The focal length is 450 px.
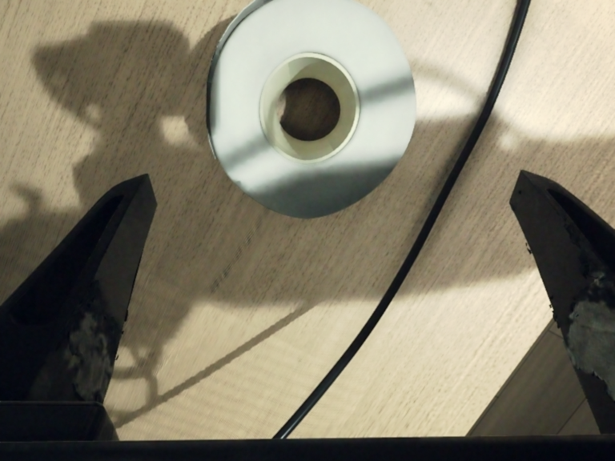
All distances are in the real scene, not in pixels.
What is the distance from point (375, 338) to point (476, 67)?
0.173 m

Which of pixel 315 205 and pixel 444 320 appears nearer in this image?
pixel 315 205

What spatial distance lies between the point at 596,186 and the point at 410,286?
0.403ft

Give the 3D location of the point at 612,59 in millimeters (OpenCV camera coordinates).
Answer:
(169, -95, 249)

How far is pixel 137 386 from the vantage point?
300 millimetres

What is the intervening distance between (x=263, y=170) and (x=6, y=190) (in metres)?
0.193

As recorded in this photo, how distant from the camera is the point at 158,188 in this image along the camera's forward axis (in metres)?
0.269

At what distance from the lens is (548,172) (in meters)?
0.264

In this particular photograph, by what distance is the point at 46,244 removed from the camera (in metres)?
0.278

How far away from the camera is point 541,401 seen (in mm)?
1140

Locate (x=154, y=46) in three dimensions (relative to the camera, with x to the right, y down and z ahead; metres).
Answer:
(-0.085, -0.103, 0.251)

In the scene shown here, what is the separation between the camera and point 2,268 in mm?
282

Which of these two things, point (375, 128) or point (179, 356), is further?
point (179, 356)

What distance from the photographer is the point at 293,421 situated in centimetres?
21.0

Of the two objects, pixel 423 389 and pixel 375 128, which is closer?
pixel 375 128

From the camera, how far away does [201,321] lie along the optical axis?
0.947 ft

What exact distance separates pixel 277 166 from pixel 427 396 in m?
0.208
